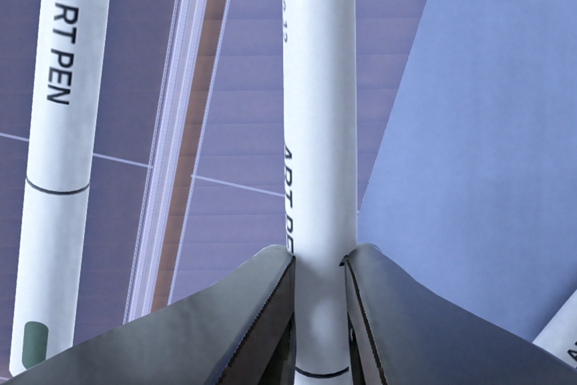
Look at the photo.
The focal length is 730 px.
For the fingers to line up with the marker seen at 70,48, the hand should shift 0.044 m to the left.
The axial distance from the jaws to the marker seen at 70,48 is 0.018 m.
